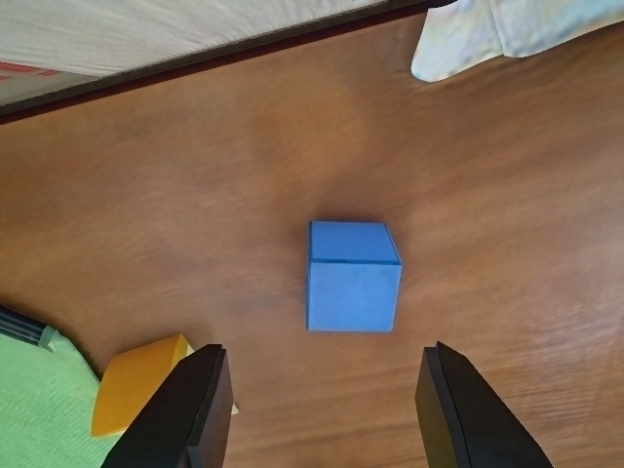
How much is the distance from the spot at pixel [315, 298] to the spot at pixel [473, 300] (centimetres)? 8cm.
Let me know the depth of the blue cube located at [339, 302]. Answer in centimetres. 12cm.
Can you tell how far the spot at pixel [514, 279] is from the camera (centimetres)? 15cm.
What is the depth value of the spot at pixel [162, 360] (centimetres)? 16cm.
